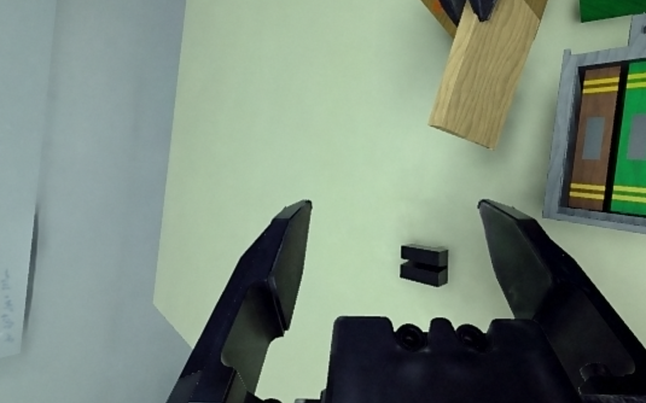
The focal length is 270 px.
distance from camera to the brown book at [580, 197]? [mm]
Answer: About 139 millimetres.
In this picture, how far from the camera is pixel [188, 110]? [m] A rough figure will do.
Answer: About 0.92 metres.
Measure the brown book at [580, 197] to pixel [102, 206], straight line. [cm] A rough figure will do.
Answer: About 159 centimetres.
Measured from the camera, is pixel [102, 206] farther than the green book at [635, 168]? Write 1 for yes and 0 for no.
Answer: 1
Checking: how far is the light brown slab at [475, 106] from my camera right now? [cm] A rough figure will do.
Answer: About 13 centimetres.
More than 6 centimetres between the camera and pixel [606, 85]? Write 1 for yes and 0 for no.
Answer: 1
